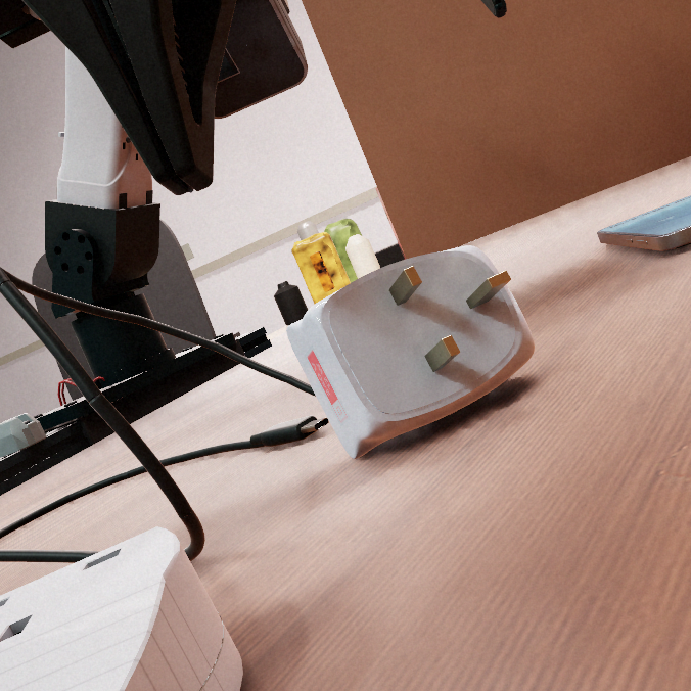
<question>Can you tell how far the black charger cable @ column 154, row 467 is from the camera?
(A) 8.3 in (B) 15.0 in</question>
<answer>A</answer>
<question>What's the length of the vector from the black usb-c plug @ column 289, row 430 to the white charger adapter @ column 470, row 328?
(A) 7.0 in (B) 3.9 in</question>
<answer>B</answer>
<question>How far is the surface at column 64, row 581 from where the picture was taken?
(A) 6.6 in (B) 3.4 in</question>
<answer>A</answer>
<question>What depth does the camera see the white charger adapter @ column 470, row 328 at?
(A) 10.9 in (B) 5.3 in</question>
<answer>A</answer>
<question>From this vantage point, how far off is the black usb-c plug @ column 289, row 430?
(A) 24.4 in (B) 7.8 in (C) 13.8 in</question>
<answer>C</answer>
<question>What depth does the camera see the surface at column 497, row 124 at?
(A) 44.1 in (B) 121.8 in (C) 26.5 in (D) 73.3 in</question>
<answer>A</answer>
